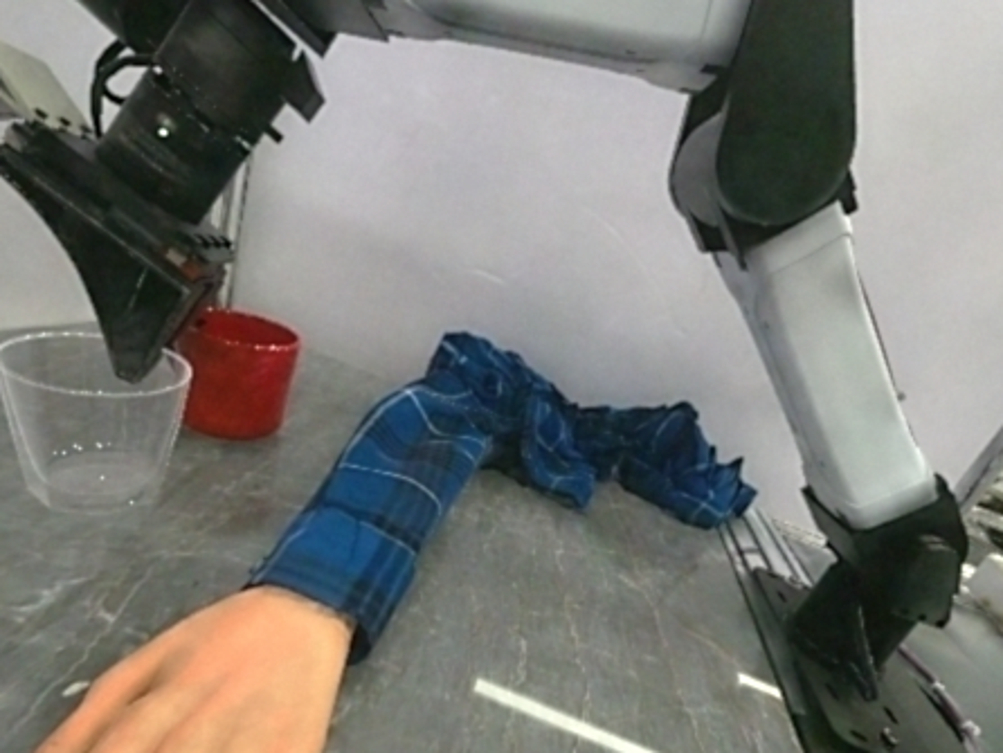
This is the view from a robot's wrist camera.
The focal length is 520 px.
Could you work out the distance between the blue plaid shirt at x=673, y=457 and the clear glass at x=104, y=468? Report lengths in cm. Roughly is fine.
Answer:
Approximately 51 cm
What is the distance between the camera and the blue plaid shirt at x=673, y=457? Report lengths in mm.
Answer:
Approximately 581 mm
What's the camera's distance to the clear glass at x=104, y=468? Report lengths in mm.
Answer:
Approximately 279 mm
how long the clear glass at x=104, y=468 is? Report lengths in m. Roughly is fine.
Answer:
Approximately 0.11 m
